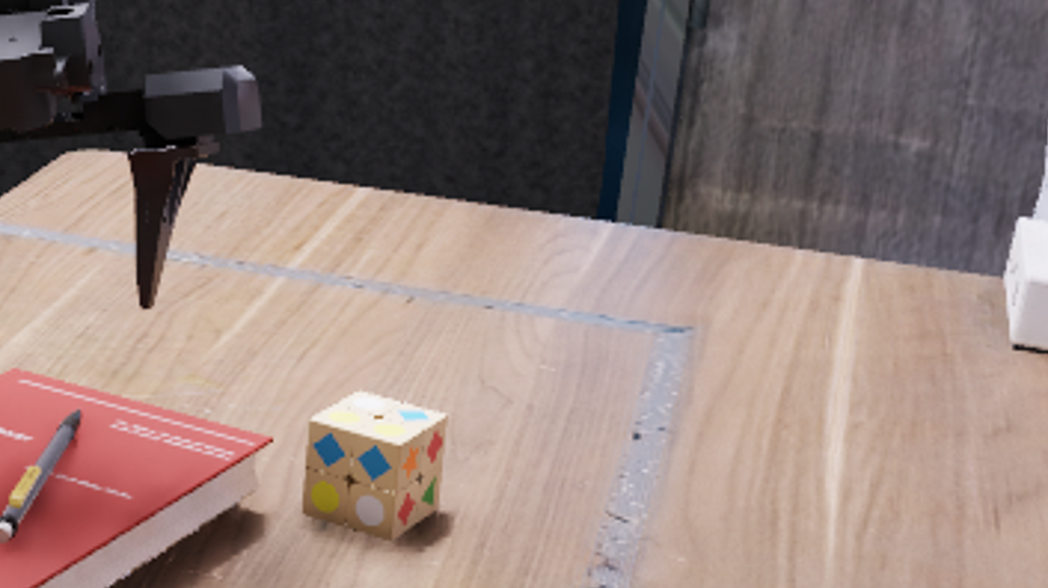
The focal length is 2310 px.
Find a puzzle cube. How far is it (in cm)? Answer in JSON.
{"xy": [384, 497], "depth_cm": 107.2}
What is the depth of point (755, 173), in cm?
272.3
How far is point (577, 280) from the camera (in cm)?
147.3
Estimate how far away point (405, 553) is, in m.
1.067
